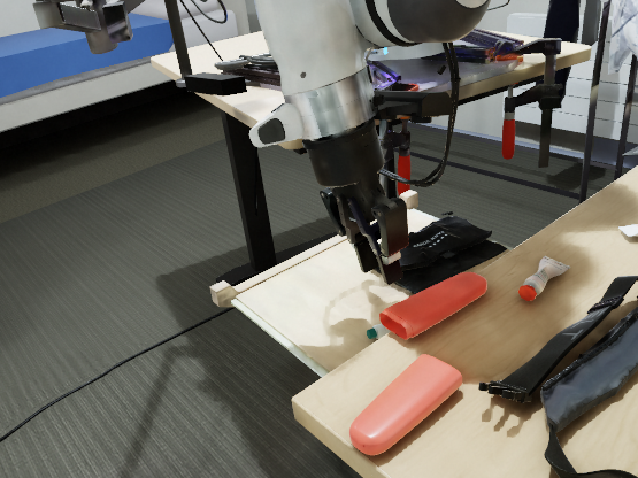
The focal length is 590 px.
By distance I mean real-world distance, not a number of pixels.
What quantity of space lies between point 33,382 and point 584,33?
7.192 feet

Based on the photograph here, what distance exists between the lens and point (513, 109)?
3.879ft

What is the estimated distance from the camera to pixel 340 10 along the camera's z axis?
53.8 centimetres

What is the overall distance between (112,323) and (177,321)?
238 millimetres

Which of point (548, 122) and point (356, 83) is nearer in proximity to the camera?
point (356, 83)

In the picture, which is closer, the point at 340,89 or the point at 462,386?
the point at 462,386

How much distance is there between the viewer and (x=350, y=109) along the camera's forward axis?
0.562 meters

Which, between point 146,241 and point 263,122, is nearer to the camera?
point 263,122

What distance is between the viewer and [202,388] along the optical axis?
1647 mm

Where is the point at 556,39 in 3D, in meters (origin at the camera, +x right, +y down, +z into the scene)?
(0.434, -0.366, 1.115)

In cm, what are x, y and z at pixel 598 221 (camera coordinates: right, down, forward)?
(33.0, -2.1, 72.5)

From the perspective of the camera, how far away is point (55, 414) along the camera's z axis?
5.300ft

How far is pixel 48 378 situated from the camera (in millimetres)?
1754

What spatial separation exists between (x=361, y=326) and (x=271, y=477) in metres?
0.809

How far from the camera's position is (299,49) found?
0.540m

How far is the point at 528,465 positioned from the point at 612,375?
112mm

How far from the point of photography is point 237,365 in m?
1.718

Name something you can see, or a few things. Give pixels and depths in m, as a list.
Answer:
- black strap (561,405): 0.457 m
- red case (473,285): 0.610 m
